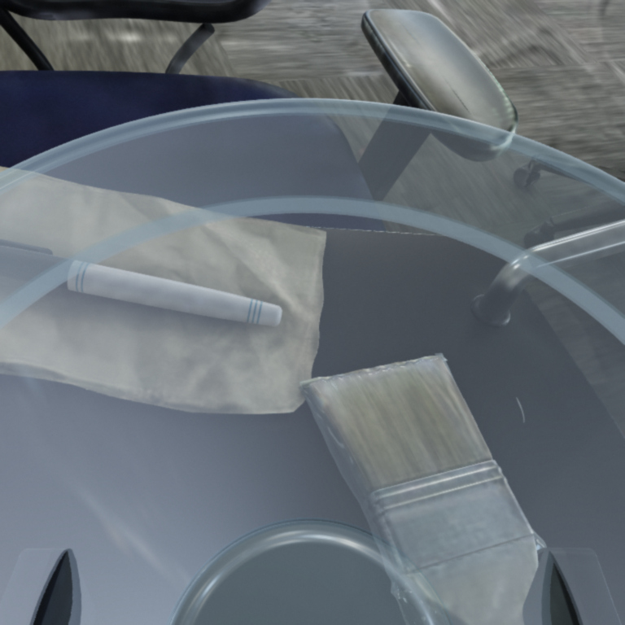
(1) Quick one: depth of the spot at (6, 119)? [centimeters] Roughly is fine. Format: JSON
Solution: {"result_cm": 68}
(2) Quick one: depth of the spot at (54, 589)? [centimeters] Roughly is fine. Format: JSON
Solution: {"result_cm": 9}
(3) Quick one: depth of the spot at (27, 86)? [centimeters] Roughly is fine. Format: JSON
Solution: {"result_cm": 72}
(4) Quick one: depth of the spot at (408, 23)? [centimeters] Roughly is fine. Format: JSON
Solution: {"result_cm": 70}
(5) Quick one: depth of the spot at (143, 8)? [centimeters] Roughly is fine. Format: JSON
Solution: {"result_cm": 80}
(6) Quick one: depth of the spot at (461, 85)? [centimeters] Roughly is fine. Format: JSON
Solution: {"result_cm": 62}
